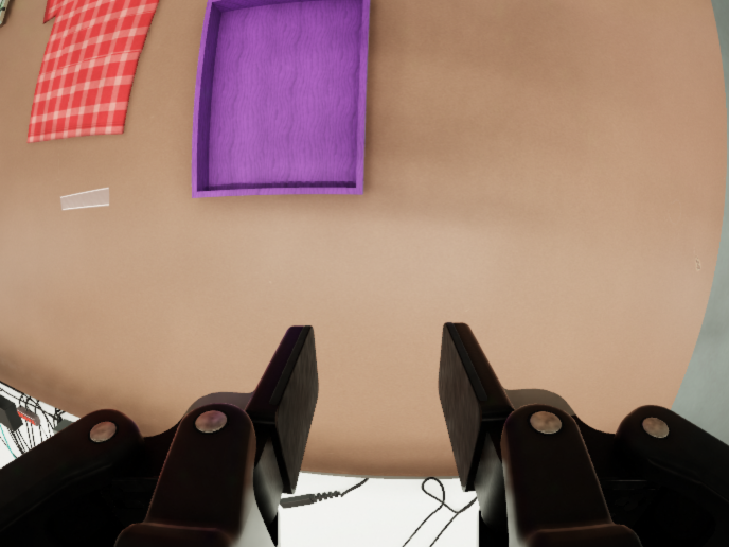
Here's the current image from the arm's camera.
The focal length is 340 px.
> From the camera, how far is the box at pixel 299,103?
398 mm.
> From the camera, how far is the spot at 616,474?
34 mm.
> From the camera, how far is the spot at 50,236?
451 mm.
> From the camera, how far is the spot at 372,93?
398 mm.
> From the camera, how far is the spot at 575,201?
422 mm.
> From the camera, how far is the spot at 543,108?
392 mm.
